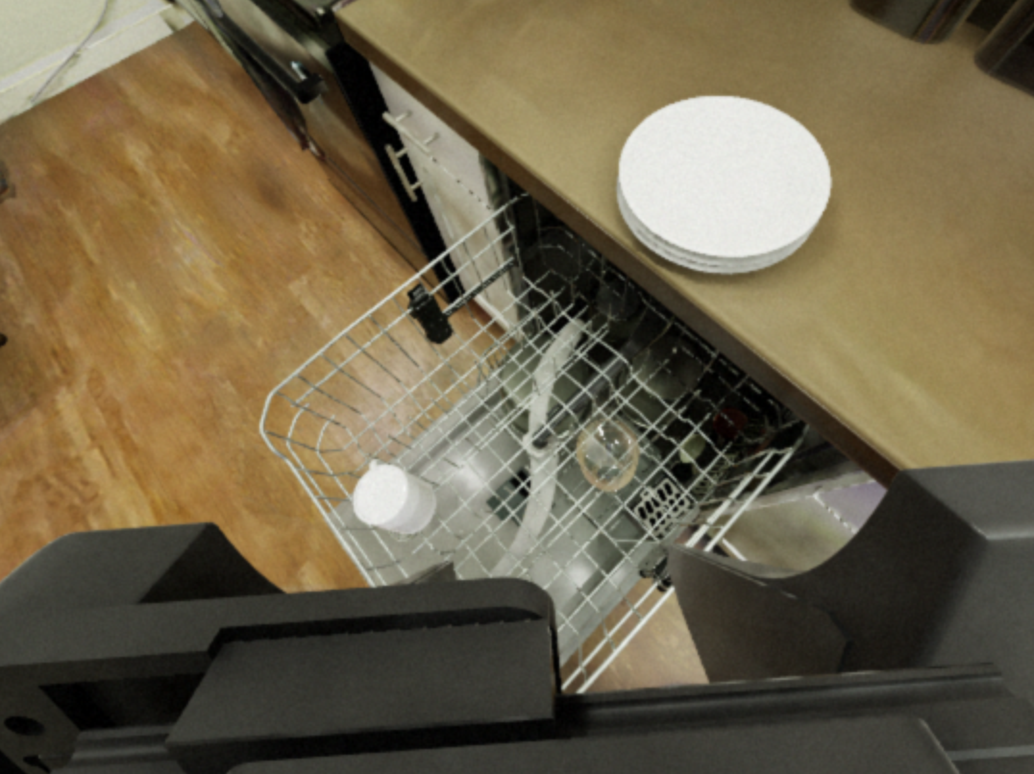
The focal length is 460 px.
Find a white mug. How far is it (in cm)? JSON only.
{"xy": [396, 498], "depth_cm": 59.7}
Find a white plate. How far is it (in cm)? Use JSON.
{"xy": [740, 187], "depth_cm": 46.6}
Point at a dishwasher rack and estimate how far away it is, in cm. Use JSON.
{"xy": [425, 310], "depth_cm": 69.8}
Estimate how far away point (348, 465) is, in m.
1.331
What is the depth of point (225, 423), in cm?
140.4
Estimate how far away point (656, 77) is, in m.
0.576
